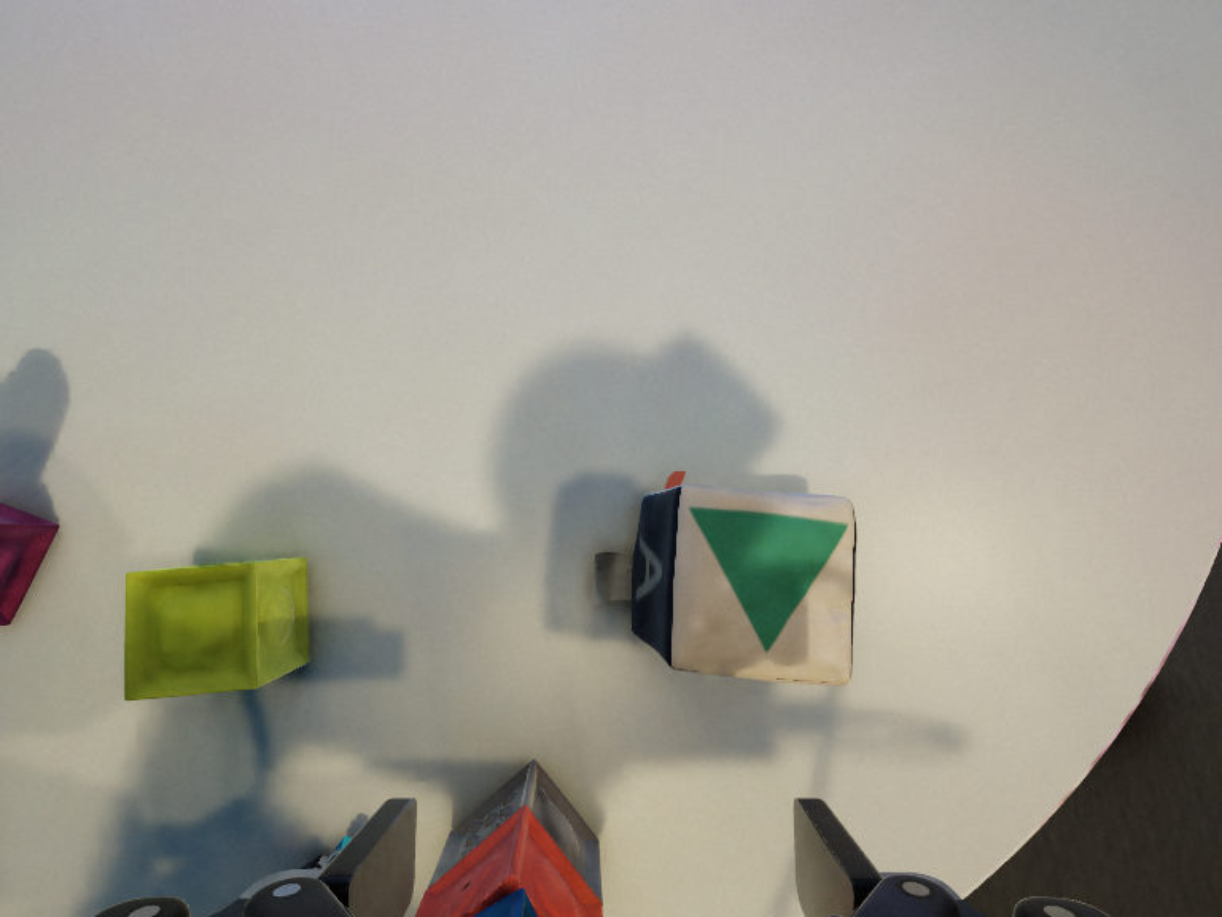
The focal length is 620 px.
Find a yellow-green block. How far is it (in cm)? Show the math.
Location: (217, 602)
Edge pixels: (210, 563), (220, 692)
Size in pixels = sqrt((220 - 210)**2 + (692 - 563)**2) = 129 px
True size ~ 5.5 cm
Depth = focal length * true size / size in pixels = 620 * 5.5 / 129 = 26.4 cm
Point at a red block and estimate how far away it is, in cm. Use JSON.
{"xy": [551, 892], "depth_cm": 23.3}
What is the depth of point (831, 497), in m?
0.267
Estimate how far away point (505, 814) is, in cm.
28.7
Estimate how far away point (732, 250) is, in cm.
35.5
